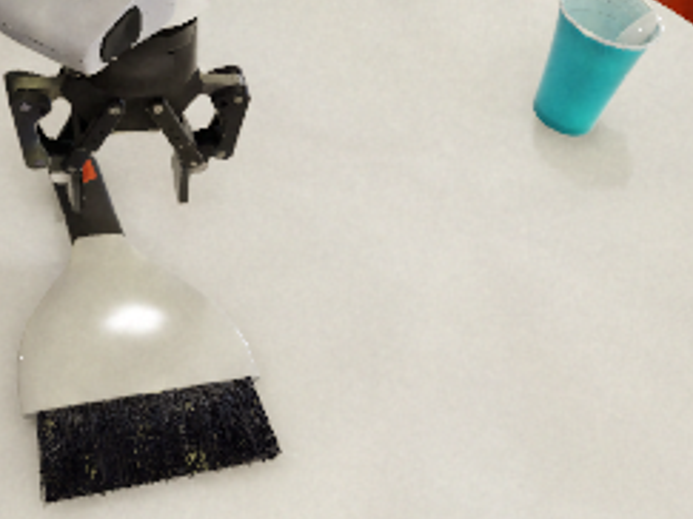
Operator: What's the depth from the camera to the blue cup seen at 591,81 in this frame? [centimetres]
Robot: 101.6 cm
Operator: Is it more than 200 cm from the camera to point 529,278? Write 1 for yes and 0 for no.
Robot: 0
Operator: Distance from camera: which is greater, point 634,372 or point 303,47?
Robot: point 303,47
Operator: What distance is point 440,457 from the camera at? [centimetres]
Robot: 80.3 cm
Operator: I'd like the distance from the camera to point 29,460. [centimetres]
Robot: 74.0 cm
